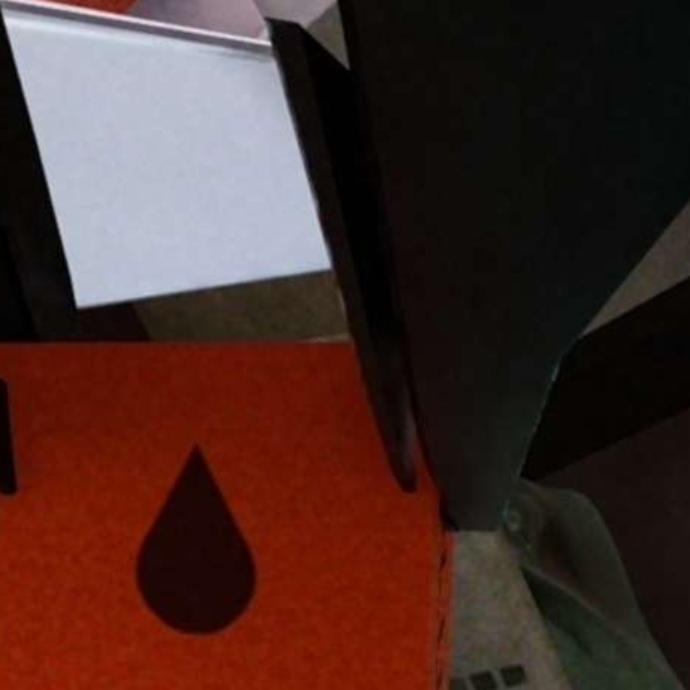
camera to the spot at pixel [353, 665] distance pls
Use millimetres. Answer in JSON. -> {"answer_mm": 77}
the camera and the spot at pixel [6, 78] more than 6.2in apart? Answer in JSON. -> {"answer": false}
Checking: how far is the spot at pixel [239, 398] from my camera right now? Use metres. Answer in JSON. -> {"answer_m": 0.080}
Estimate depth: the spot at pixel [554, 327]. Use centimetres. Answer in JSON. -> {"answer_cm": 5.3}
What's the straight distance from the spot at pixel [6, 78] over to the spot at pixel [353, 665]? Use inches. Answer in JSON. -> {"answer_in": 2.3}
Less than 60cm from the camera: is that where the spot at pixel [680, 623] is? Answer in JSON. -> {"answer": false}
